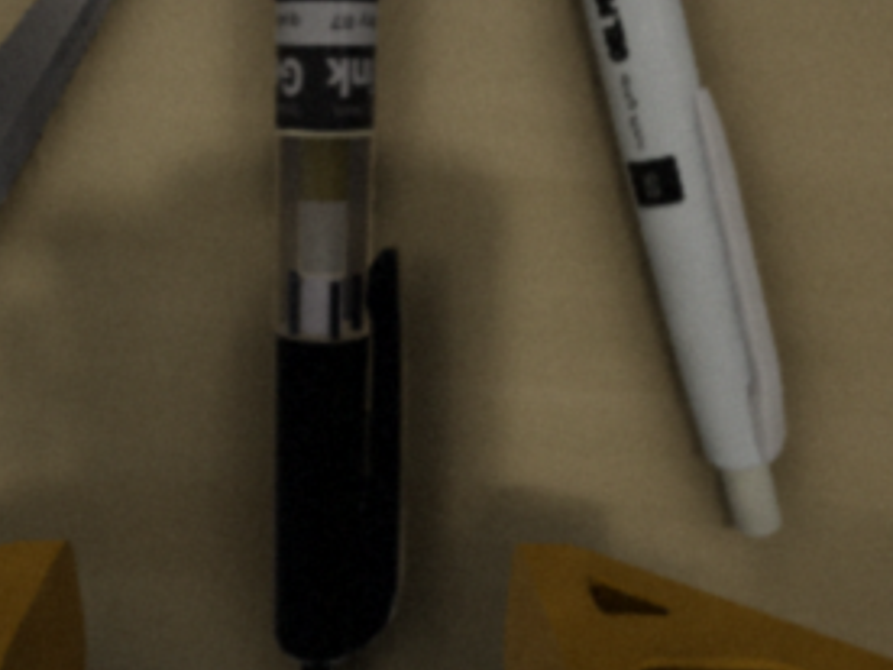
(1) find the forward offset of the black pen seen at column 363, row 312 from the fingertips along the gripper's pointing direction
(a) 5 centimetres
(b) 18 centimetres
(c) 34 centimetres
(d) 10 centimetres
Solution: a
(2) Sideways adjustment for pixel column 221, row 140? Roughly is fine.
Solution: Left 1 centimetre.
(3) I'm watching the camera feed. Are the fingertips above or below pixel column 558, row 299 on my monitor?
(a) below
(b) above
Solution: a
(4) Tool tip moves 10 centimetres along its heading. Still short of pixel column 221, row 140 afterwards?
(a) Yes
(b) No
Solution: b
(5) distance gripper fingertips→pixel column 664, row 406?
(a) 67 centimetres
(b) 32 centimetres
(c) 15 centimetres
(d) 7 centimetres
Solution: d
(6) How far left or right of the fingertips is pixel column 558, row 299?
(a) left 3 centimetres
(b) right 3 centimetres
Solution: b
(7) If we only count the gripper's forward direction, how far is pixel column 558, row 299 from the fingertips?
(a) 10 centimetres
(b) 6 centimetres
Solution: b
